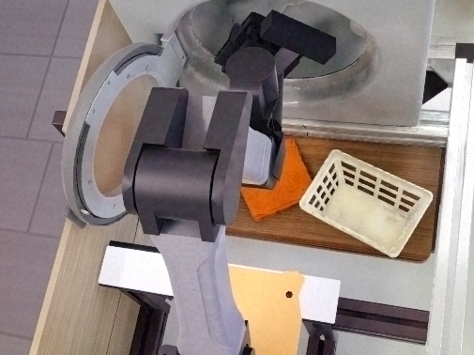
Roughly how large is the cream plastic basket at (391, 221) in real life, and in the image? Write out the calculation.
Actual size ≈ 15.0 cm
Edge pixels: (316, 174), (415, 227)
Size in pixels = √((415 − 316)² + (227 − 174)²) = 112 px
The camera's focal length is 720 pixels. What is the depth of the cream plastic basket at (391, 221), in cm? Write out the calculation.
Depth = focal length × actual size ÷ size in pixels = 720 × 15.0 ÷ 112 = 96.4 cm
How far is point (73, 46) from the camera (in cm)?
240.2
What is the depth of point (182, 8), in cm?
86.8
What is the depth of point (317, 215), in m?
0.988
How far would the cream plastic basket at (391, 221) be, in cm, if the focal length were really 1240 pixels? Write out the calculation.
Depth = focal length × actual size ÷ size in pixels = 1240 × 15.0 ÷ 112 = 166.1 cm
